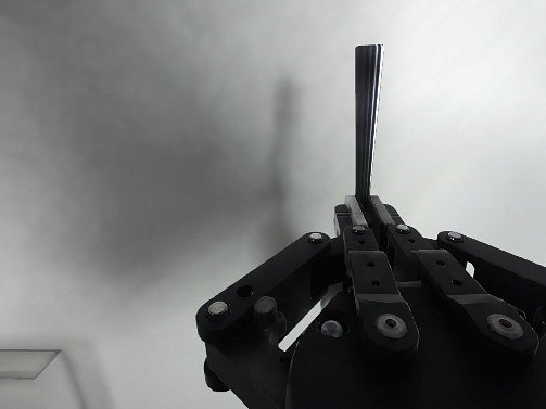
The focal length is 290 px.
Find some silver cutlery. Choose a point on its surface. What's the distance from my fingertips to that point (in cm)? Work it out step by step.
Where the fingertips would meet: pixel (361, 211), depth: about 16.8 cm
Silver cutlery: pixel (366, 114), depth: about 15.5 cm
Ahead = object depth - fingertip depth = 15.5 - 16.8 = -1.3 cm
Right of the fingertips: about 0.1 cm
Down from the fingertips: about -5.3 cm
Straight-line distance = sqrt(ahead^2 + right^2 + down^2) = sqrt((-1.3)^2 + 0.1^2 + (-5.3)^2) = 5.5 cm
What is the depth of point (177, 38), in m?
0.231
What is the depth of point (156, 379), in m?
0.350
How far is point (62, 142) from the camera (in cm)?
26.3
